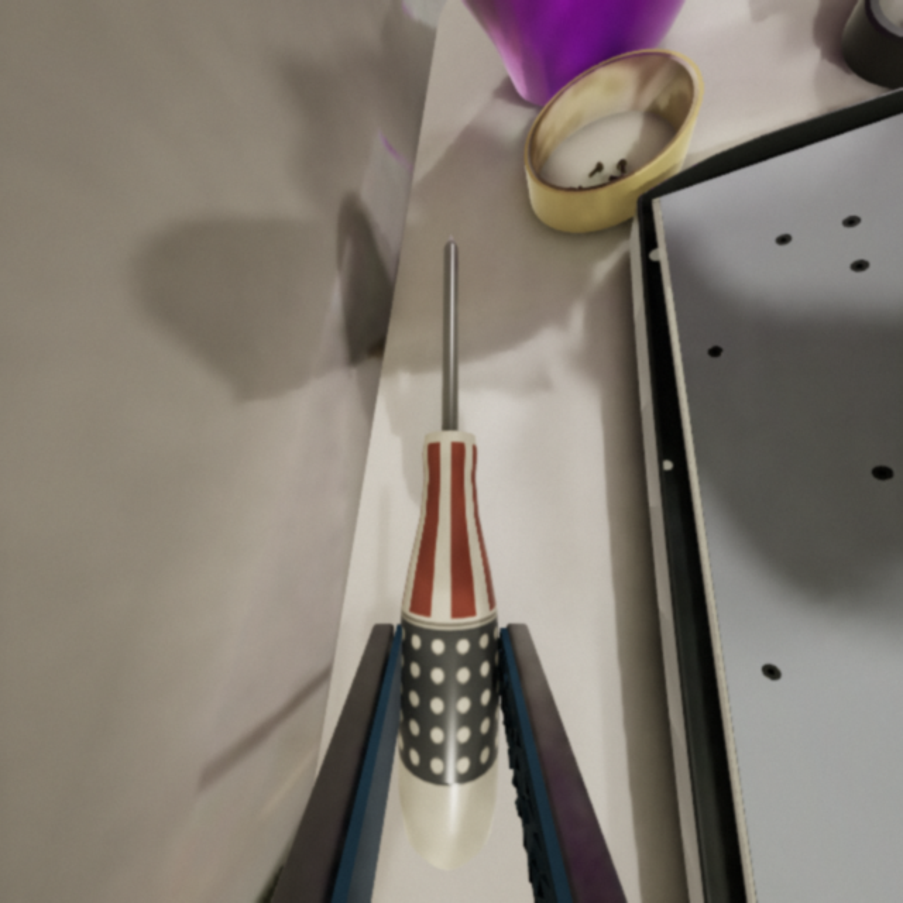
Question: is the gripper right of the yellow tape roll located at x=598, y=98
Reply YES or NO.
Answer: NO

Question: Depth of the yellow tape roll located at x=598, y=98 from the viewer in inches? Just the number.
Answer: 7.0

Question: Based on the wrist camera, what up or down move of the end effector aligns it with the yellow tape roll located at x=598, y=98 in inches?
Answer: up 9.8

